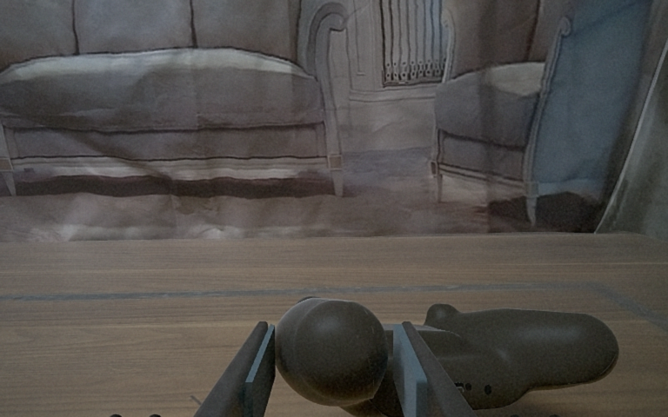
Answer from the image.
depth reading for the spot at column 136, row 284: 49 cm
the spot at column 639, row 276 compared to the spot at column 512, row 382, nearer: the spot at column 512, row 382
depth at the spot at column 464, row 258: 57 cm
